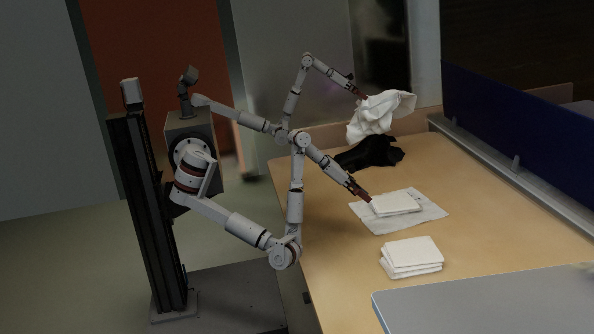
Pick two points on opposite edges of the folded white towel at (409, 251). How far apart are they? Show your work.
Physical size ≈ 16.3 cm
Edge pixels: (387, 254), (437, 248)
Size in pixels = sqrt((437 - 387)^2 + (254 - 248)^2) = 50 px
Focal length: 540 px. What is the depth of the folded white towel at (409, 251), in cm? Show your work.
Depth = focal length * physical size / size in pixels = 540 * 16.3 / 50 = 176.0 cm
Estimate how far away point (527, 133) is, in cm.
205.3
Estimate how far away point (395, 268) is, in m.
1.710
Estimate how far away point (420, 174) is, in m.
2.412
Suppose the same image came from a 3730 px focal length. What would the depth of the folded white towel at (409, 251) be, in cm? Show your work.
Depth = focal length * physical size / size in pixels = 3730 * 16.3 / 50 = 1216.0 cm
